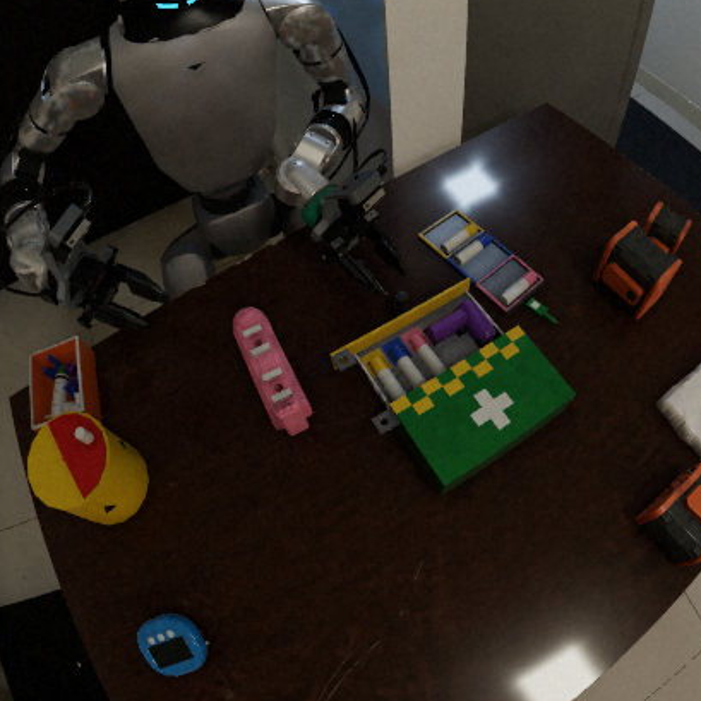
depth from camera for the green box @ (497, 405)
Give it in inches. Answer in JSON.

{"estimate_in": 20.6}

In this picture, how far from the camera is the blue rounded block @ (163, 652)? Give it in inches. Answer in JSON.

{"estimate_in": 17.7}

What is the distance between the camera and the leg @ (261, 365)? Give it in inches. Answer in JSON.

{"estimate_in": 23.3}

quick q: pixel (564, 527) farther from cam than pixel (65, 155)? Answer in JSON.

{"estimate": false}

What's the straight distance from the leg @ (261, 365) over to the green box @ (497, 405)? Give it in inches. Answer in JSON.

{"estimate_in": 10.9}

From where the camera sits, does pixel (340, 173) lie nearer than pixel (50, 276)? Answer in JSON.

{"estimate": false}

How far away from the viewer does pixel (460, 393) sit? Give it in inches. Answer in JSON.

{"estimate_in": 21.1}

